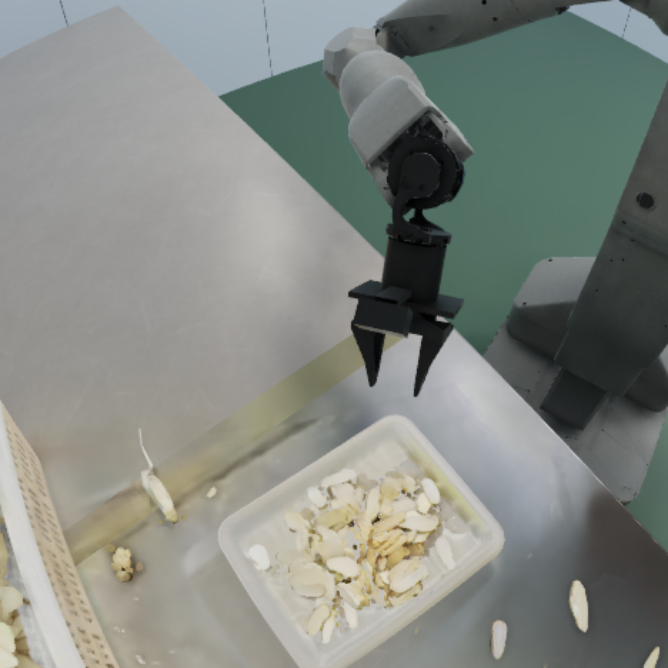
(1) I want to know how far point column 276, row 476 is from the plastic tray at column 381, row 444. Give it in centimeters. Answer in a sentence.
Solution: The direct distance between point column 276, row 476 and the plastic tray at column 381, row 444 works out to 13.4 centimetres.
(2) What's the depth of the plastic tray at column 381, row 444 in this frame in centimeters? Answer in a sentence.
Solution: Measured from the camera, the plastic tray at column 381, row 444 is 63.3 centimetres away.
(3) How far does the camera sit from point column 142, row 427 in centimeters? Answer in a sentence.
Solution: Point column 142, row 427 has a depth from the camera of 67.7 centimetres.
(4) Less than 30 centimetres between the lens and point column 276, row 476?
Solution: no
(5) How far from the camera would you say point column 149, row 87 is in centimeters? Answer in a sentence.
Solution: The distance from the camera to point column 149, row 87 comes out to 123.0 centimetres.
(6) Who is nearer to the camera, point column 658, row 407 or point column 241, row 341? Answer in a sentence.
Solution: Weighing point column 658, row 407 against point column 241, row 341 for camera distance, the nearer is point column 241, row 341.
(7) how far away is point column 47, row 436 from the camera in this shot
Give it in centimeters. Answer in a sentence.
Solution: The camera is separated from point column 47, row 436 by 67.8 centimetres.
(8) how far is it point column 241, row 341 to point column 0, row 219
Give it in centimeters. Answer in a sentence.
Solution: The Euclidean distance from point column 241, row 341 to point column 0, row 219 measures 68.5 centimetres.
